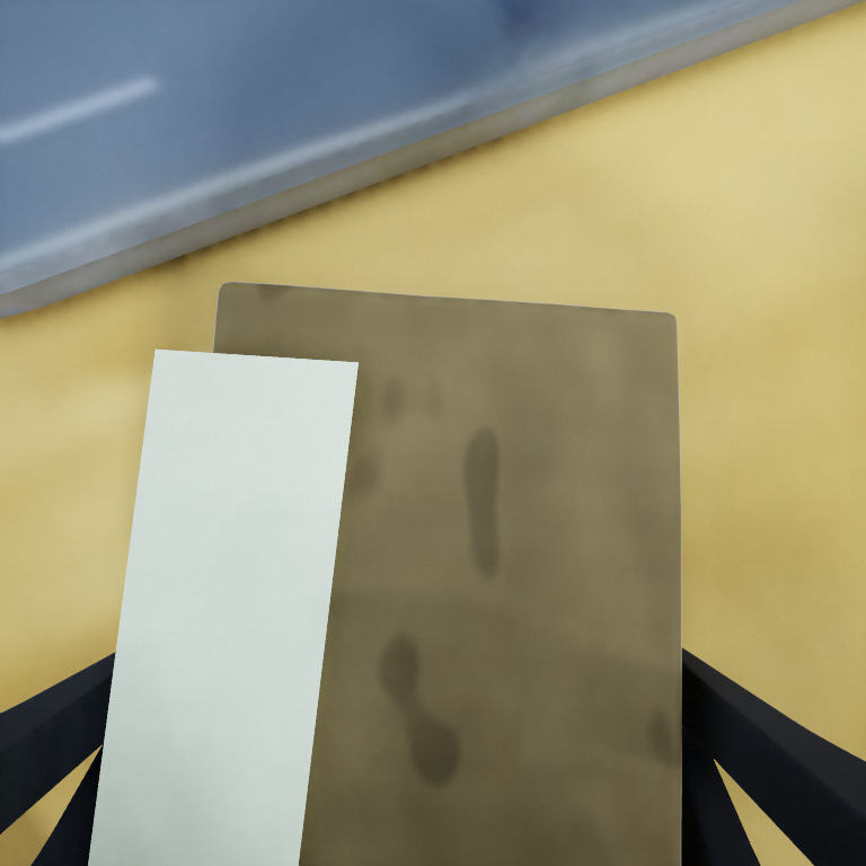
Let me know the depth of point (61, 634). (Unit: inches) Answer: 5.9 in.
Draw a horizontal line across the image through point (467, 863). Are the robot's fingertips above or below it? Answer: Above.
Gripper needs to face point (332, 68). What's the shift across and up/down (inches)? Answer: Left 0.9 in, up 4.4 in.
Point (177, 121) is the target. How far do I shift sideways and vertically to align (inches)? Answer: Left 2.5 in, up 3.9 in.
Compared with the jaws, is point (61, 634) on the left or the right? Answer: Left.
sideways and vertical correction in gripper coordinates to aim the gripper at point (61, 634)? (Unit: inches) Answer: Left 3.7 in, down 0.9 in.
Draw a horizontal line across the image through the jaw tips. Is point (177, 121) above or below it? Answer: Above.
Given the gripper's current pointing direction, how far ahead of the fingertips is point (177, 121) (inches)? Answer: 3.2 in.
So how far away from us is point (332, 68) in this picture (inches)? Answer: 5.9 in.
